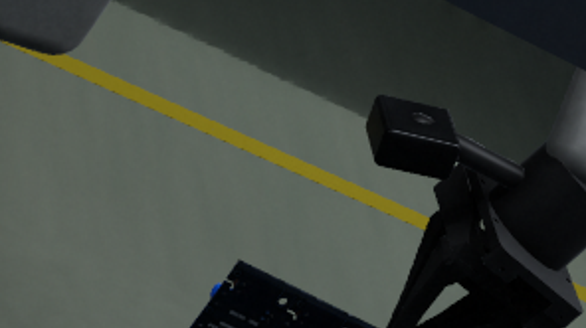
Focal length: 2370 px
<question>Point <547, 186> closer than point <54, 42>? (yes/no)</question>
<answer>yes</answer>
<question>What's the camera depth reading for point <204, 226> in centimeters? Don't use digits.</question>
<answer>three hundred twenty-five centimetres</answer>
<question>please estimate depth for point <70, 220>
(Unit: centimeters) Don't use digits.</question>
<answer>three hundred seven centimetres</answer>
